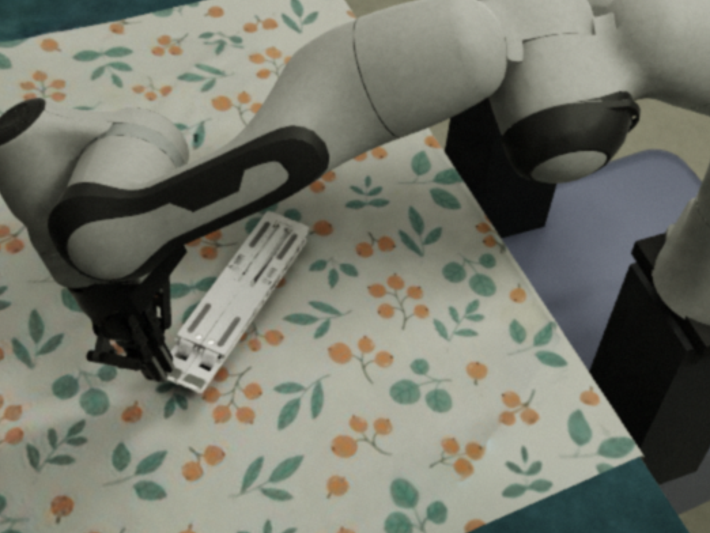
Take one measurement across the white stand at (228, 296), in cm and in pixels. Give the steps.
Real size ≈ 6.1 cm
Opposite edges: (212, 285), (255, 315)
Apparent size = √((255 − 212)² + (315 − 285)²) = 52 px
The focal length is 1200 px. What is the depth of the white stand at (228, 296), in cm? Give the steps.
Depth = focal length × real size / apparent size = 1200 × 6.1 / 52 = 140.8 cm
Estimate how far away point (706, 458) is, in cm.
186.1
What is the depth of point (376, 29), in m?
0.999
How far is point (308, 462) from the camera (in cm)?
129.9
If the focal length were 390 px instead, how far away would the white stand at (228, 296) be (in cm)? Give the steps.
Depth = focal length × real size / apparent size = 390 × 6.1 / 52 = 45.8 cm
